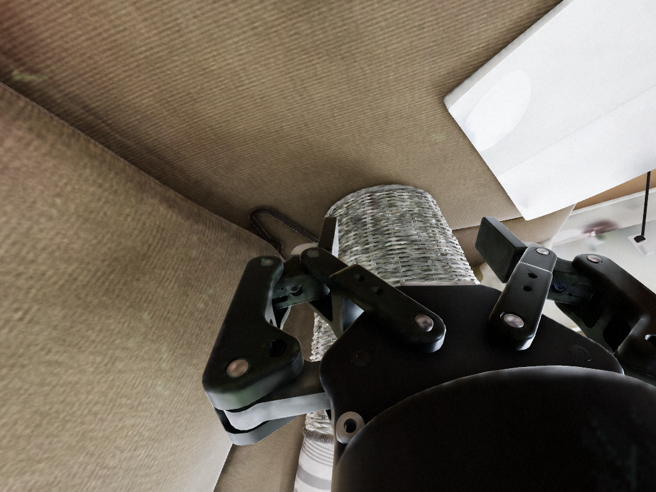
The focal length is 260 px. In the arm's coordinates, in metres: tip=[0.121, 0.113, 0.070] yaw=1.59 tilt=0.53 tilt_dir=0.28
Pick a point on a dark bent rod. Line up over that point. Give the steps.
Dark bent rod: at (297, 229)
Spot straight below the gripper: (366, 91)
Gap right in the picture ~ -0.103 m
Gap up in the picture ~ -0.209 m
Picture right, in the arm's axes = (cos(yaw), sin(yaw)) = (cos(1.59), sin(1.59)) = (-0.019, 1.000)
Picture up, in the arm's axes = (-sin(yaw), cos(yaw)) = (-1.000, -0.019)
Move = gap right * picture right + gap up * picture up = -0.103 * (-0.019, 1.000) + (-0.209) * (-1.000, -0.019) = (0.211, -0.099) m
Target = tip + move = (0.121, 0.113) + (0.211, -0.099) = (0.332, 0.014) m
Length of the move = sqrt(0.211**2 + (-0.099)**2) = 0.233 m
Lined up already (within 0.02 m)? 0.233 >= 0.02, so no
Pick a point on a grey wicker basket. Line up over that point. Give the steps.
Grey wicker basket: at (373, 194)
Spot straight below the gripper: (366, 91)
Gap right in the picture ~ 0.011 m
Gap up in the picture ~ -0.131 m
Picture right, in the arm's axes = (cos(yaw), sin(yaw)) = (cos(1.59), sin(1.59)) = (-0.019, 1.000)
Picture up, in the arm's axes = (-sin(yaw), cos(yaw)) = (-1.000, -0.019)
Move = gap right * picture right + gap up * picture up = 0.011 * (-0.019, 1.000) + (-0.131) * (-1.000, -0.019) = (0.131, 0.013) m
Target = tip + move = (0.121, 0.113) + (0.131, 0.013) = (0.252, 0.126) m
Length of the move = sqrt(0.131**2 + 0.013**2) = 0.132 m
Lined up already (within 0.02 m)? 0.132 >= 0.02, so no
